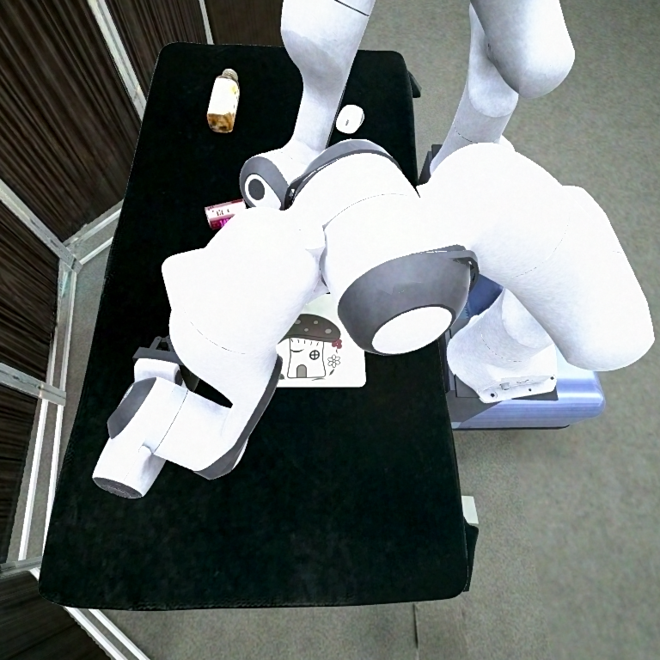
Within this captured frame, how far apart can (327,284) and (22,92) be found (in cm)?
135.2

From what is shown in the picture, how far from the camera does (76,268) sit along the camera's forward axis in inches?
66.39

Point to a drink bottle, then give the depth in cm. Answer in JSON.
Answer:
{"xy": [229, 88], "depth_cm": 104.1}

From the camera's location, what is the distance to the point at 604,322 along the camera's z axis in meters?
0.455

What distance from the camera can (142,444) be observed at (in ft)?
1.752

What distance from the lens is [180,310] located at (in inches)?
14.82

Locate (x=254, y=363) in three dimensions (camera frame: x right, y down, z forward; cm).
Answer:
(-7.5, 3.4, 40.7)

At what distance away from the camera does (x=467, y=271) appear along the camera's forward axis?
12.71 inches

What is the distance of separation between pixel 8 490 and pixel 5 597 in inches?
10.88

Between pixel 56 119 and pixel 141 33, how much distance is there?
1.338ft

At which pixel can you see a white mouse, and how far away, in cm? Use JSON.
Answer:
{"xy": [351, 123], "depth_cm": 106.1}

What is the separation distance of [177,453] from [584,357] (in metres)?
0.524

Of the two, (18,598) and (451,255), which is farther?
(18,598)

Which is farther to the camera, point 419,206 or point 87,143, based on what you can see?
point 87,143

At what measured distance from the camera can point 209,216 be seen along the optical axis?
89.8cm

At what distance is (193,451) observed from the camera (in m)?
0.542

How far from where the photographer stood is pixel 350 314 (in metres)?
0.321

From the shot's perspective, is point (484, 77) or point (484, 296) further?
point (484, 296)

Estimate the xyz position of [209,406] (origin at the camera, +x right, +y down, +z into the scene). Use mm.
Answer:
(-170, 107, 573)
